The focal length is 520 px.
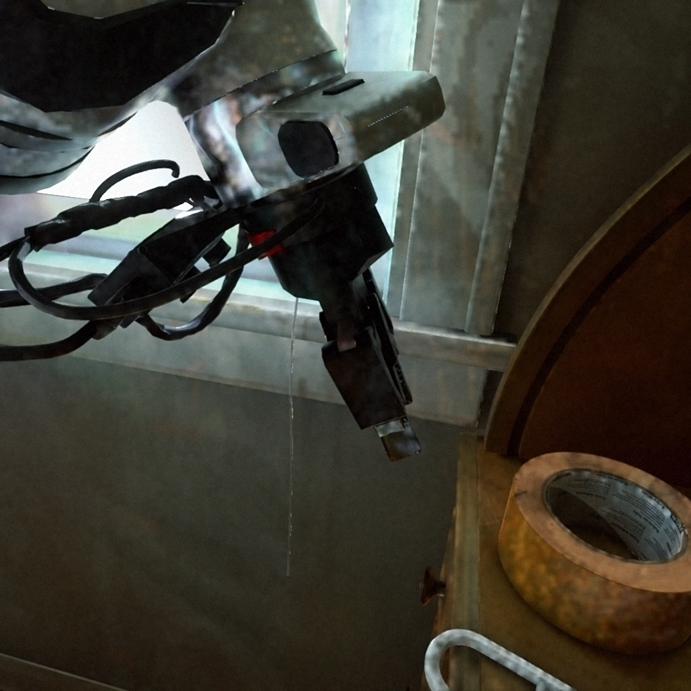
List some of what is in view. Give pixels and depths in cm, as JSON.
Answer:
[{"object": "tape roll", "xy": [628, 602], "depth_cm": 26.8}, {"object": "white coat hanger", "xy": [433, 675], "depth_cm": 25.6}]

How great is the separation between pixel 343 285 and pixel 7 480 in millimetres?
664

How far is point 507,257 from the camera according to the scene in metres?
0.443

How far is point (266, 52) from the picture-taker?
0.224 metres

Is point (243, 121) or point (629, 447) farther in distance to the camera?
point (629, 447)

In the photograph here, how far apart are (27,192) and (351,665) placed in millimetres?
692

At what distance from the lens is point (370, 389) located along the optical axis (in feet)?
0.886

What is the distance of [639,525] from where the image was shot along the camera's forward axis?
34.2 cm

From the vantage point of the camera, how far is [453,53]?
38.1cm

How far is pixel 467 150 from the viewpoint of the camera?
1.329 feet

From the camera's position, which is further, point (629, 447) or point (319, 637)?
point (319, 637)

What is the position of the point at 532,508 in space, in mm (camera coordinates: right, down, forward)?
(113, 98, 313)

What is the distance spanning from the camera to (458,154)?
408 mm

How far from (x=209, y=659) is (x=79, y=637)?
0.740 feet

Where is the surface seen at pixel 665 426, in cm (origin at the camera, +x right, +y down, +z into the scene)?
(24.8, 6.3, 40.1)

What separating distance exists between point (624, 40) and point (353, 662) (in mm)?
749

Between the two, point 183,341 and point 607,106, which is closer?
point 607,106

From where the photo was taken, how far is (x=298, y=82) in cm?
23.2
